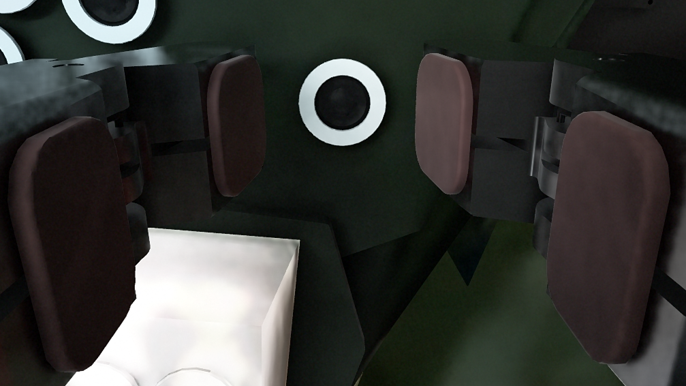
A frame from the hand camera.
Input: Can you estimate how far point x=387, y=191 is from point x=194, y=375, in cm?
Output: About 8.3 cm
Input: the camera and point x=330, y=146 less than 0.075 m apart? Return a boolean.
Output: False
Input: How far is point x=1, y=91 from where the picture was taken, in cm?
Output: About 6.9 cm
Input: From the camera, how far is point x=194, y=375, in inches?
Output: About 6.3 in
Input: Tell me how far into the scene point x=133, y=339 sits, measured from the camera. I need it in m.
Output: About 0.156 m
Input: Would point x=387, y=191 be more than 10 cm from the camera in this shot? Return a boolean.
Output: True
